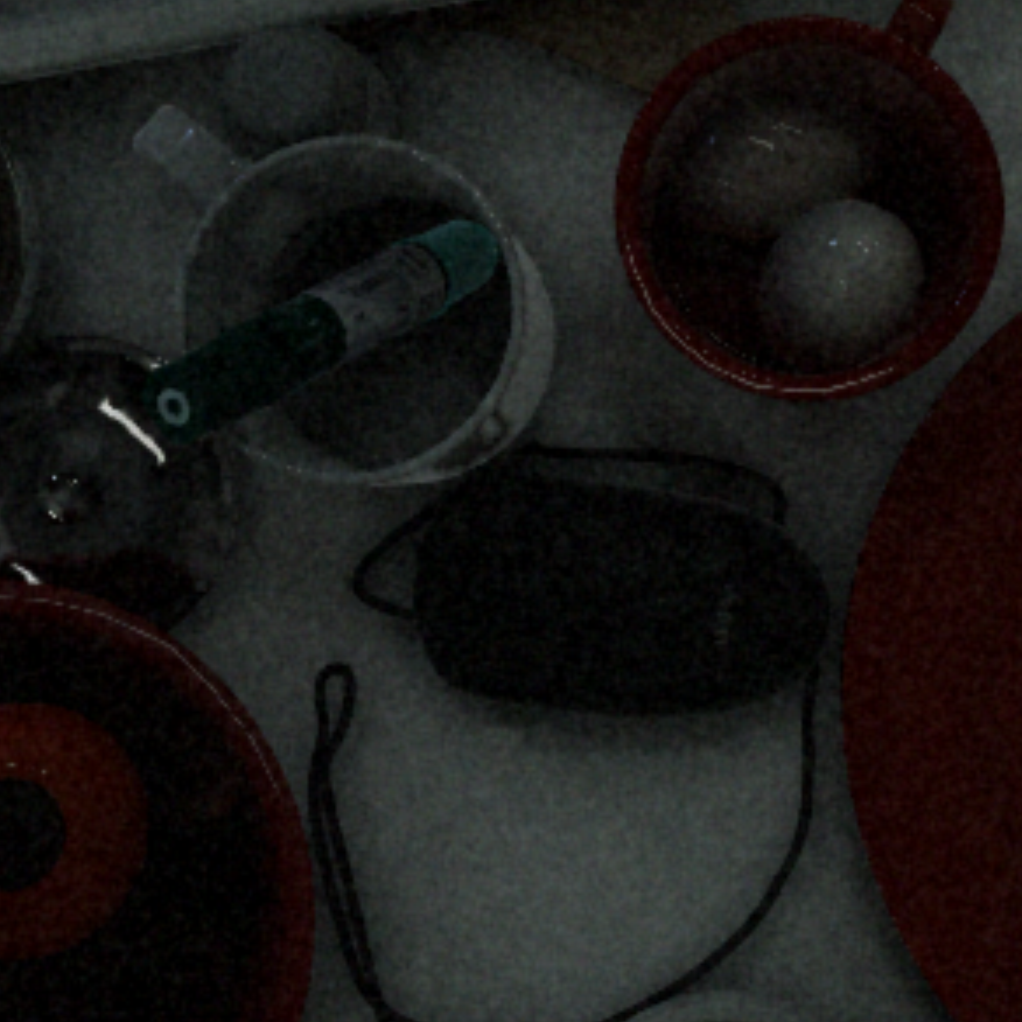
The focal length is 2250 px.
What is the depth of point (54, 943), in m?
0.56
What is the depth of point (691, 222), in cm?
61.2
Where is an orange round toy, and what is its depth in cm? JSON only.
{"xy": [43, 876], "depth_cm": 55.0}
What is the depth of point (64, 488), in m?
0.60
